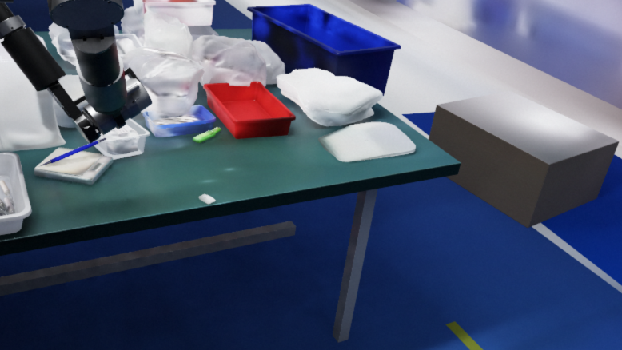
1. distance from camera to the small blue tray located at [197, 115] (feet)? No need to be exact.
5 feet
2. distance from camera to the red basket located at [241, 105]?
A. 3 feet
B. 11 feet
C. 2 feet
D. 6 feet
D. 6 feet
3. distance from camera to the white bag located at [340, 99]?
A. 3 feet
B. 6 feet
B. 6 feet
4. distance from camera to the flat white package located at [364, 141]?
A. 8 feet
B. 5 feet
B. 5 feet
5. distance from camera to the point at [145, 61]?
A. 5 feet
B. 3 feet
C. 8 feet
A. 5 feet
